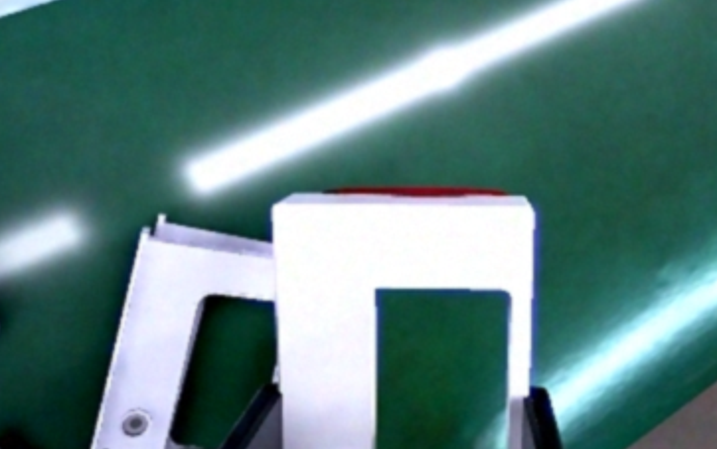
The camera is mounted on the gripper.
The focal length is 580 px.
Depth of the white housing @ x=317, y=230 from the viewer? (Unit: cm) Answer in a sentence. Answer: Along the camera's viewing axis, the white housing @ x=317, y=230 is 14.2 cm out.
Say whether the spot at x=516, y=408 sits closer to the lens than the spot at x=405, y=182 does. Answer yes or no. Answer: yes
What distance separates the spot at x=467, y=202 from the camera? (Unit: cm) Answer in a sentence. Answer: The spot at x=467, y=202 lies at roughly 13.8 cm from the camera.
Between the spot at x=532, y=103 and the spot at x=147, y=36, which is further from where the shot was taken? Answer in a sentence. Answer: Depth comparison of the spot at x=147, y=36 and the spot at x=532, y=103: the farther is the spot at x=532, y=103.
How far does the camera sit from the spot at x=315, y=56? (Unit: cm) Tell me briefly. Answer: The depth of the spot at x=315, y=56 is 25.1 cm.
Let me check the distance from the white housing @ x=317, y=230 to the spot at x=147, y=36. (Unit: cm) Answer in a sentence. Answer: The real-world distance between the white housing @ x=317, y=230 and the spot at x=147, y=36 is approximately 14.2 cm.
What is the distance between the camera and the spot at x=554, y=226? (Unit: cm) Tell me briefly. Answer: The depth of the spot at x=554, y=226 is 28.8 cm.
